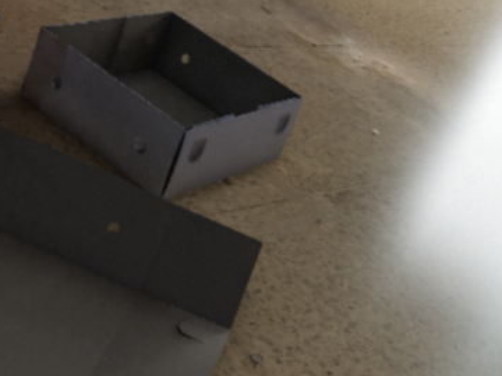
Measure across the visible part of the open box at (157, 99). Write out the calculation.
Physical size ≈ 25.6 cm
Opposite edges: (46, 26), (258, 165)
Size in pixels = sqrt((258 - 46)^2 + (165 - 26)^2) = 254 px
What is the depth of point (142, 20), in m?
1.092
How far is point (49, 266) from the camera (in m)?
0.769
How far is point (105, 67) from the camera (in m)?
1.090
